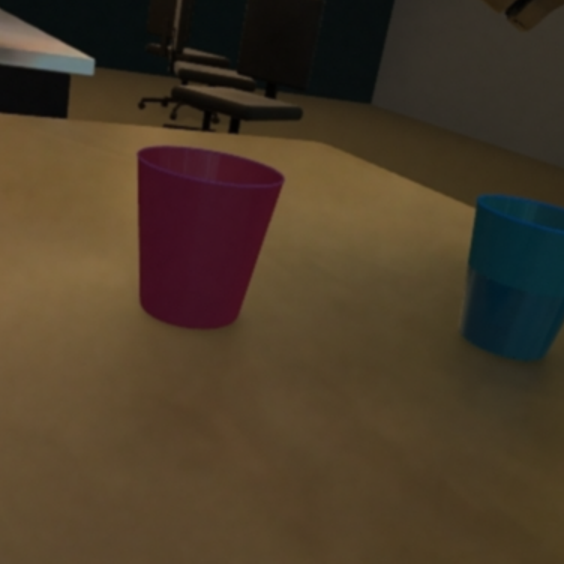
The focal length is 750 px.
(1) checking depth order, the spot at pixel (255,494) or the magenta plastic cup seen at (221,203) nearer the camera? Use a full sentence.
Solution: Of the magenta plastic cup seen at (221,203) and the spot at pixel (255,494), the one nearer the lens is the spot at pixel (255,494).
(2) How far is the blue plastic cup seen at (533,252) from where the picture was taken in m? Use a full sentence.
Solution: The z-distance from the camera to the blue plastic cup seen at (533,252) is 0.407 metres.
(3) 1 metre: is the spot at pixel (312,330) farther than that from the camera? (yes/no)
Solution: No
